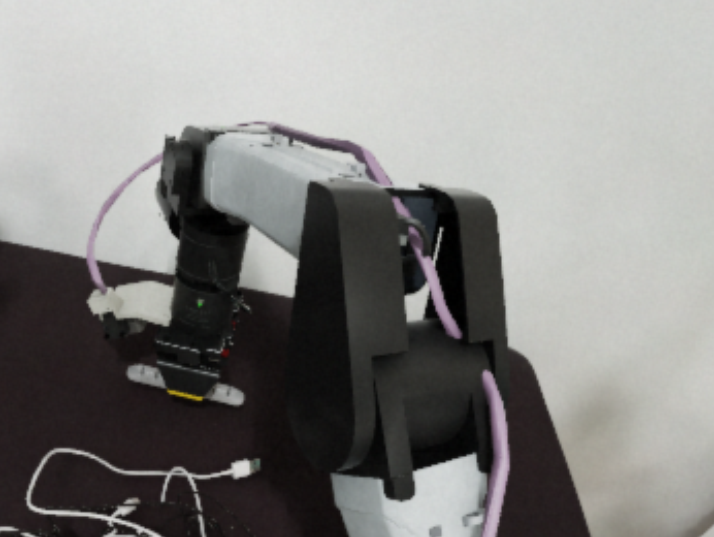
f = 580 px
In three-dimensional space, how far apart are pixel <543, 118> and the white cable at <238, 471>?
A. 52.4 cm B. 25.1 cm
A
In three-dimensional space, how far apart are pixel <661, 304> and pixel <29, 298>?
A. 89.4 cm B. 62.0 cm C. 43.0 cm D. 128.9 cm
A
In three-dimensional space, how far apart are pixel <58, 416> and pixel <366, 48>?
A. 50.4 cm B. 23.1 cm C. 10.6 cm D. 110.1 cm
A
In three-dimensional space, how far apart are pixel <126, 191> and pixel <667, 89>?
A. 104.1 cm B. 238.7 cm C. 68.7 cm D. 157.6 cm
C
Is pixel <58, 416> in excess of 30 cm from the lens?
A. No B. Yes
B
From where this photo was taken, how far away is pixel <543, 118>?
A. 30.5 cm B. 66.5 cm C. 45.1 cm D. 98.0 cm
B
